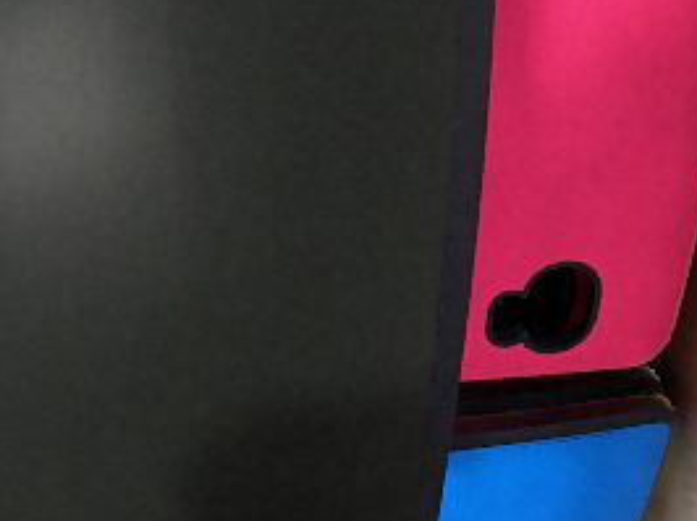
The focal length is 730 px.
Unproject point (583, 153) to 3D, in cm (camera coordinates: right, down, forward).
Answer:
(4.9, -2.2, 14.4)

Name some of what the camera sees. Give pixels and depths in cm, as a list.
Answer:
- black phone case (221, 354): 6.0 cm

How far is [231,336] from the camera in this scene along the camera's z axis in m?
0.060

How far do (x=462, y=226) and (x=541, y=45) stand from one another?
8.6 cm

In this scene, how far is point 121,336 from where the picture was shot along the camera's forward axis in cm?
5.9

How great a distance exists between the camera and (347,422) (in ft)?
0.213

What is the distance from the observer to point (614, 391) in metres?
0.183

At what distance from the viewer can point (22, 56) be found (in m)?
0.049

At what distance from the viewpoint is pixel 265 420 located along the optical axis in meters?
0.064

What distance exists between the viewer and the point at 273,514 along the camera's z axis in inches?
2.70

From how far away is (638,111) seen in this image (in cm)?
14.0

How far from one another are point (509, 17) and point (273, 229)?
0.093 m

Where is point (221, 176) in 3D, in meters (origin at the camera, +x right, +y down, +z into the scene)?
(-0.010, -0.006, 0.054)

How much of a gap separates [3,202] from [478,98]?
0.039 metres
